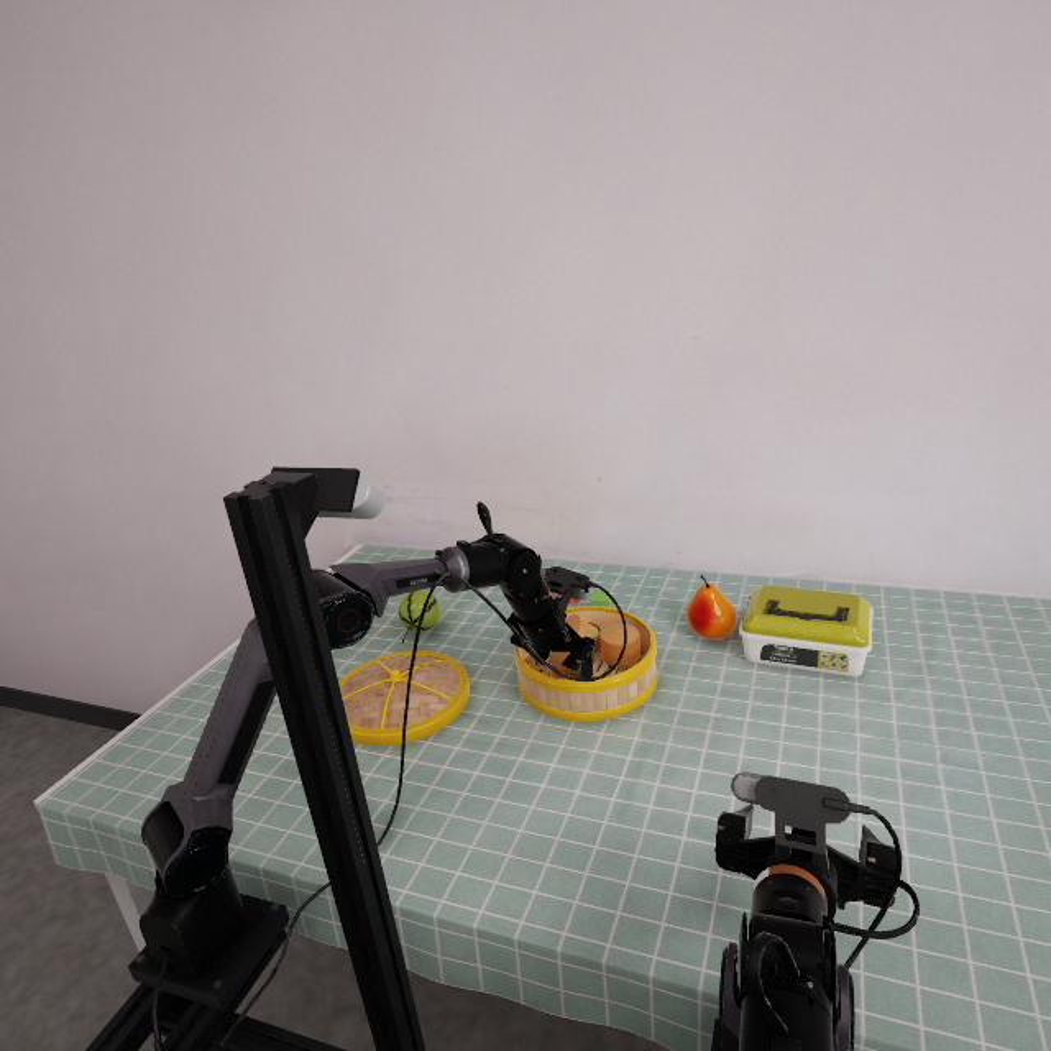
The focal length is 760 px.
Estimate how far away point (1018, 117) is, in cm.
103.4
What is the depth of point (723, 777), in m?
0.966
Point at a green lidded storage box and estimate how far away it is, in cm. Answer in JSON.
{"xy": [777, 637], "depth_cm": 113.8}
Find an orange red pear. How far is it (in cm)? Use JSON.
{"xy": [706, 603], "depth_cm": 122.9}
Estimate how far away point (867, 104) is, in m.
1.088
